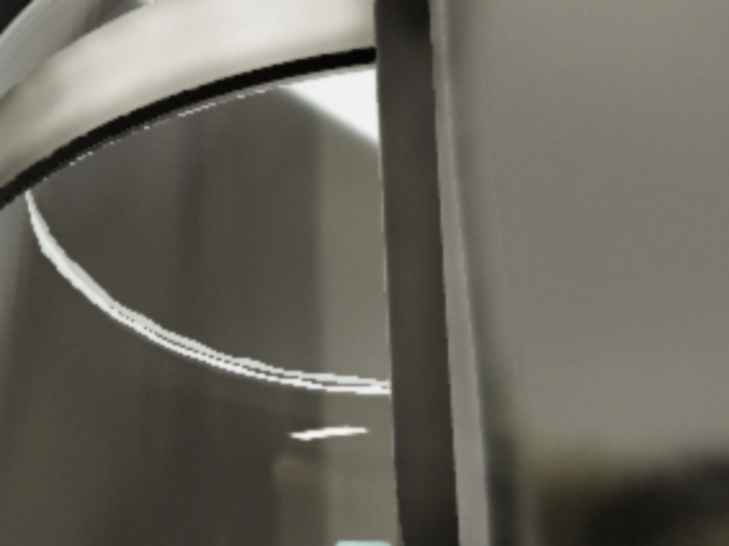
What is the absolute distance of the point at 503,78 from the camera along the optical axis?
0.138 m

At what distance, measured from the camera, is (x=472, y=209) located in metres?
0.132

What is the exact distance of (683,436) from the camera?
0.118 meters

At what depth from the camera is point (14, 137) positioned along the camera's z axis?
231 millimetres

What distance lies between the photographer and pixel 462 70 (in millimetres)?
140

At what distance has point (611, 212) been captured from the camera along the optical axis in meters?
0.130

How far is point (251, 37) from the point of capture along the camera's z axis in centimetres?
21.6

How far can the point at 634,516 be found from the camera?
0.115 m
